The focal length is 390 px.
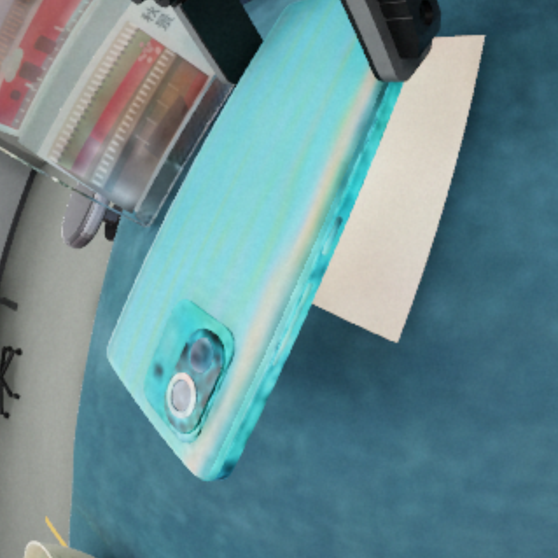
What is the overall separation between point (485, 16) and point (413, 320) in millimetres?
150

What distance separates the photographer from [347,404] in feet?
0.49

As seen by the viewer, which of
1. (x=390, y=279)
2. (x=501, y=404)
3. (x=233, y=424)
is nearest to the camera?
(x=233, y=424)

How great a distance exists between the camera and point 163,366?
10.9 centimetres

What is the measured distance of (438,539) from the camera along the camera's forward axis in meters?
0.11

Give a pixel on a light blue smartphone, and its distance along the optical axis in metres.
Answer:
(212, 247), 0.110 metres

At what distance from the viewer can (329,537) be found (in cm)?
13.7

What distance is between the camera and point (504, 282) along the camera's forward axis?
0.394 ft

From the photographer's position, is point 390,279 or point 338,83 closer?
point 338,83

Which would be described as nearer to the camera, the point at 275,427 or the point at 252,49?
the point at 252,49

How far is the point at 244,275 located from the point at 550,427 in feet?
0.35

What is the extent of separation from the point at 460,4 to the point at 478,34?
0.03 metres

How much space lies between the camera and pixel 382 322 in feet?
0.48

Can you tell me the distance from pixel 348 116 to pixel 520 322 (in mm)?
88

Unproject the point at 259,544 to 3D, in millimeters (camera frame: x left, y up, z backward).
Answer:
(11, -125, -156)

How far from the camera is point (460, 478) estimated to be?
11.4 cm

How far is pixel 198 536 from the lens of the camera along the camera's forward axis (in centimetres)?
18.0

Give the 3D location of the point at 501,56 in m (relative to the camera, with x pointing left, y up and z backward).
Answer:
(-0.099, 0.094, -0.133)
